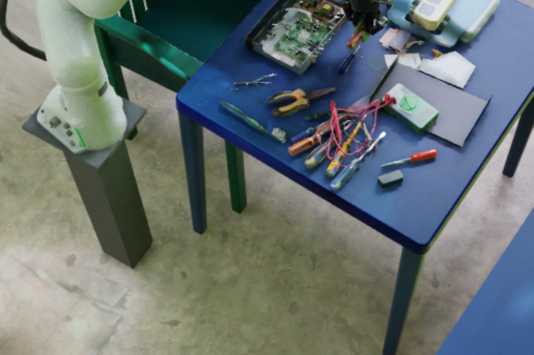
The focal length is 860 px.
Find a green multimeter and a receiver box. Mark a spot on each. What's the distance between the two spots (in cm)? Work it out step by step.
Green multimeter: at (419, 115), depth ≈ 205.3 cm
Receiver box: at (276, 29), depth ≈ 224.3 cm
Gap across the image ≈ 41.2 cm
Depth gap = 224.3 − 205.3 = 19.0 cm
Distance = √(gap across the image² + depth gap²) = √(41.2² + 19.0²) = 45.4 cm
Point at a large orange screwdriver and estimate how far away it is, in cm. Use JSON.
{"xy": [305, 144], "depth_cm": 204.3}
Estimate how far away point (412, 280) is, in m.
2.07
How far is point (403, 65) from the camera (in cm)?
216.0
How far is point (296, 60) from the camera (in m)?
2.19
